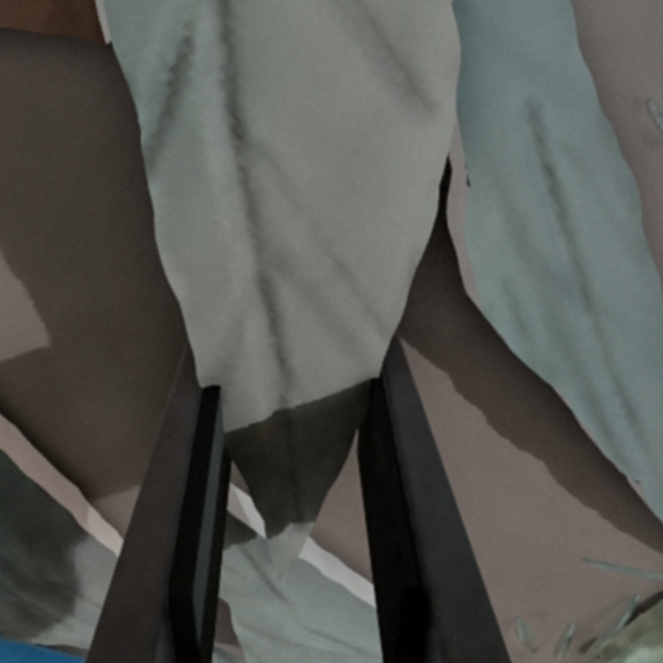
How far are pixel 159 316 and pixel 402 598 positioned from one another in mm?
77

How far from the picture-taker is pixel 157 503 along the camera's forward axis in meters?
0.090

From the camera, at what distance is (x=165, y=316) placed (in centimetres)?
13.8

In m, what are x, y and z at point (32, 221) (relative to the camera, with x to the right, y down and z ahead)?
(-0.059, -0.022, 0.125)

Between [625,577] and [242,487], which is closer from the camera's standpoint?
[242,487]

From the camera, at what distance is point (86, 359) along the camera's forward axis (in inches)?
5.64

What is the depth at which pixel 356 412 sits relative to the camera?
120 millimetres

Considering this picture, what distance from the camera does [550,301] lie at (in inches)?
4.92

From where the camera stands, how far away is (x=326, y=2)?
3.04 inches

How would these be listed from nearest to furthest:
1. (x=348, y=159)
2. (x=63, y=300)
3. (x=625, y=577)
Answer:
1. (x=348, y=159)
2. (x=63, y=300)
3. (x=625, y=577)

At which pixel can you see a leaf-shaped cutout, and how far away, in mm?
(340, 96), 83 mm

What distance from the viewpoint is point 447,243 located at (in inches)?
5.25

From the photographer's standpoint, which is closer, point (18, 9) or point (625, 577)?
point (18, 9)

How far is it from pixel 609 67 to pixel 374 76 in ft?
0.185

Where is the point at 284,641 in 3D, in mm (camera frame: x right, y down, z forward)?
(-13, 78, 178)

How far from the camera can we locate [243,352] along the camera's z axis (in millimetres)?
107

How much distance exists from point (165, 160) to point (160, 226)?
10 millimetres
